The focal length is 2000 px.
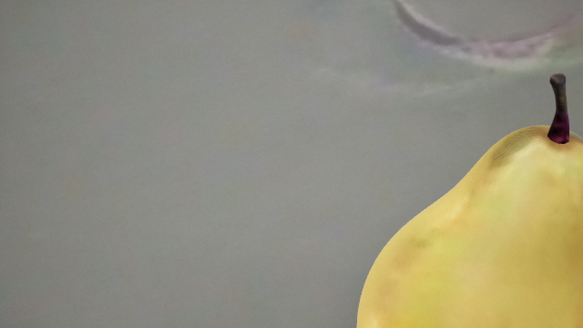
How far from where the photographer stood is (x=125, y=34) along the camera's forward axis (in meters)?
0.726

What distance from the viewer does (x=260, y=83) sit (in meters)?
0.701

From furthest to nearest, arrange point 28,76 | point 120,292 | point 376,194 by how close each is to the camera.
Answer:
point 28,76 > point 376,194 > point 120,292

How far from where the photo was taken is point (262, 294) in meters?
0.609

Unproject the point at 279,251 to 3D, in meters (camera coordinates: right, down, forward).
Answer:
(-0.004, 0.027, 0.626)

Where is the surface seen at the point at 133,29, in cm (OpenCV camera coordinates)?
(-5.8, -4.9, 72.8)

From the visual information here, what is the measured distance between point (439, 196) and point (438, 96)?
5.8cm

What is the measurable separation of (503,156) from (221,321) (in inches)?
4.85

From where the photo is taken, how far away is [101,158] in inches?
26.15

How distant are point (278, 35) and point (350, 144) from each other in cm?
7.1

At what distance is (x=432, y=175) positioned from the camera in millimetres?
659

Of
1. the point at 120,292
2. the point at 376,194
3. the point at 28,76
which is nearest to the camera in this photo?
the point at 120,292

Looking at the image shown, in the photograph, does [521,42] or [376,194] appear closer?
[376,194]

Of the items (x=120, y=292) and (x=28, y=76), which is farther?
(x=28, y=76)

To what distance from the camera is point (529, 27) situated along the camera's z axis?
2.407 ft

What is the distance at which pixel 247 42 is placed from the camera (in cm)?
72.3

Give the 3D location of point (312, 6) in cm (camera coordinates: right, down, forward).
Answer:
(0.8, -5.8, 74.3)

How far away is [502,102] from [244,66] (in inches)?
3.63

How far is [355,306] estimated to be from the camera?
0.605 m

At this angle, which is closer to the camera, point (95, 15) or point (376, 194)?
point (376, 194)

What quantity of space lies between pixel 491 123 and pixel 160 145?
113 millimetres

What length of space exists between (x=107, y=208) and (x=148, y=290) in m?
0.044

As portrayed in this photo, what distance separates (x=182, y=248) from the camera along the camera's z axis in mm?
626
